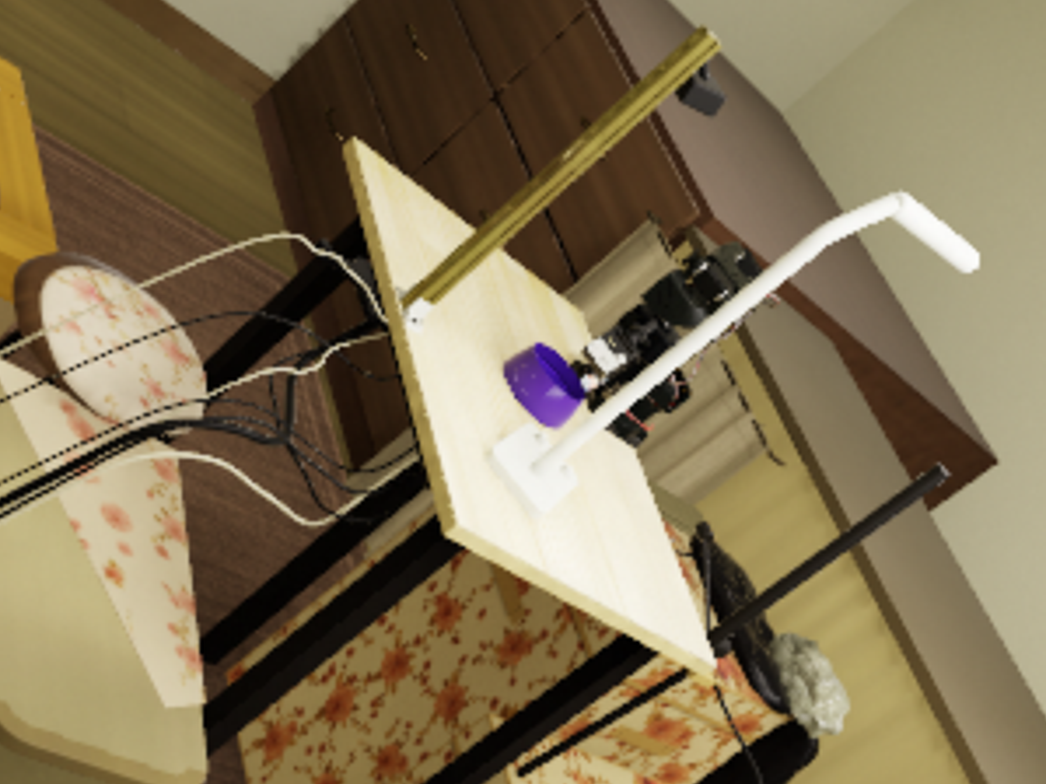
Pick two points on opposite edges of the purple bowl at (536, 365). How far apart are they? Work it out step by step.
Actual span ≈ 8.7 cm
Opposite edges: (514, 355), (573, 414)
Span in the image = √((573 - 514)² + (414 - 355)²) = 83 px
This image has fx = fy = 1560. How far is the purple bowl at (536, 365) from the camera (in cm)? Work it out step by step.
Depth = focal length × actual span / span in the image = 1560 × 8.7 / 83 = 163.5 cm
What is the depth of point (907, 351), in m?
3.242
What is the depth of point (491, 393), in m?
1.592
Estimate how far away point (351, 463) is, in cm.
288.6
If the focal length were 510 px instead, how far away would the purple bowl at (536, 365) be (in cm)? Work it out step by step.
Depth = focal length × actual span / span in the image = 510 × 8.7 / 83 = 53.5 cm
